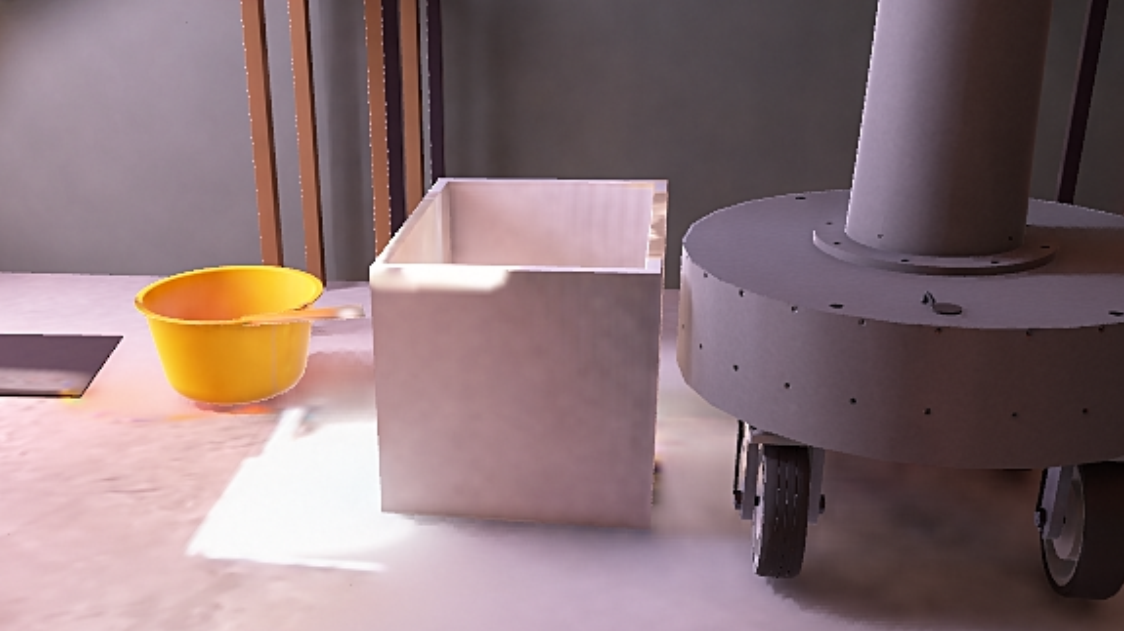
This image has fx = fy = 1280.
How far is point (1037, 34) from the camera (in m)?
1.260
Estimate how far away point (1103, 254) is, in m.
1.351
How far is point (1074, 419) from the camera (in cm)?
119.5
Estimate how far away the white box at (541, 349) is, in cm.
147.6
